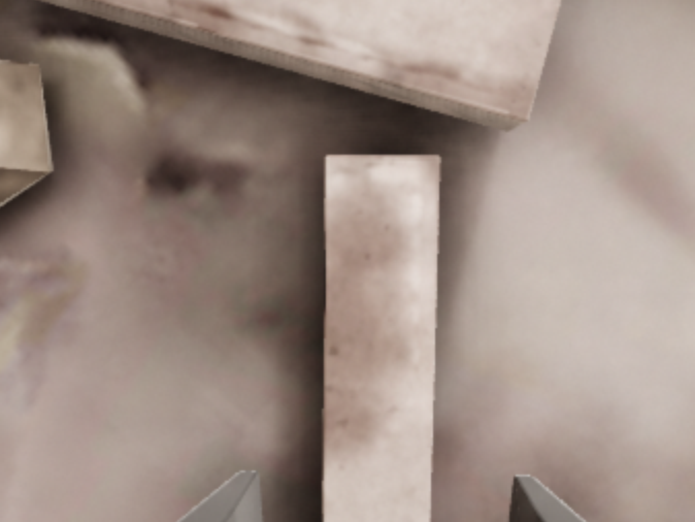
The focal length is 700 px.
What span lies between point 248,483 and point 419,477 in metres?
0.025

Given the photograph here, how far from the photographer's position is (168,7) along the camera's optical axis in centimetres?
9.2

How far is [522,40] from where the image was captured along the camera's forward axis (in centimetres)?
8.8

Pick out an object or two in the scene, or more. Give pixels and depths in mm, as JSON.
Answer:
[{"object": "short rectangular block", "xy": [394, 364], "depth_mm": 100}]

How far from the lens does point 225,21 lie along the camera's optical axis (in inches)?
3.59

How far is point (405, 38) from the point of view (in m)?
0.090

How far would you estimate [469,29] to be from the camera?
8.9 centimetres

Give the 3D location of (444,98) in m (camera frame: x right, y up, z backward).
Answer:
(0.013, 0.021, -0.090)

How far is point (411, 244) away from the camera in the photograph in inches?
3.85

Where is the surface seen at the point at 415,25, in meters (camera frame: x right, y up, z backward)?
(0.009, 0.030, -0.089)

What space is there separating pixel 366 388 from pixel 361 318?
0.010 metres

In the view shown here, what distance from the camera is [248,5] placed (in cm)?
9.1

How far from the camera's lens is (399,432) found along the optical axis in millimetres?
101

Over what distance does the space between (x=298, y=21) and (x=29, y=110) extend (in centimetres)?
4.5

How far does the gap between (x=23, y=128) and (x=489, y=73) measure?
68mm
